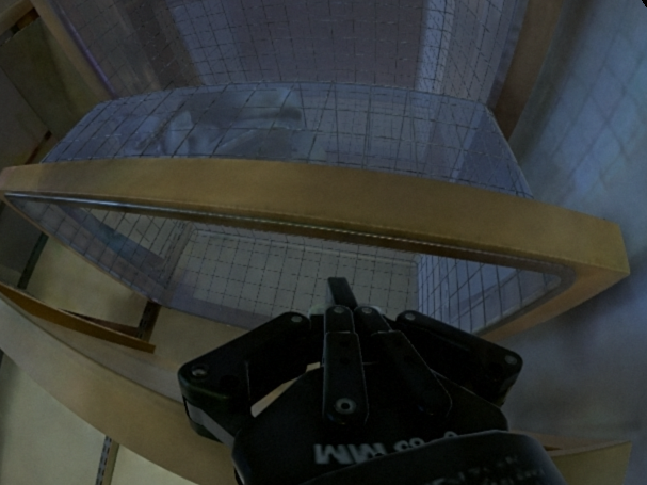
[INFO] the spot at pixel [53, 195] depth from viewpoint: 0.20 m
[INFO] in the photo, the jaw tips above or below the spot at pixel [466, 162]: Below
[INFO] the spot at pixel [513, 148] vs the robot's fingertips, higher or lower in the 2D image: Higher
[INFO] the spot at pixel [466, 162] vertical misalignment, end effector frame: Up 0.08 m
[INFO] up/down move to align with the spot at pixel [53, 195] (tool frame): Up 0.06 m
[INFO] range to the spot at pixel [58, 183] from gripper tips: 0.23 m
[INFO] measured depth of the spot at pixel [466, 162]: 0.16 m
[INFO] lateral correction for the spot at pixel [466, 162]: Right 0.09 m
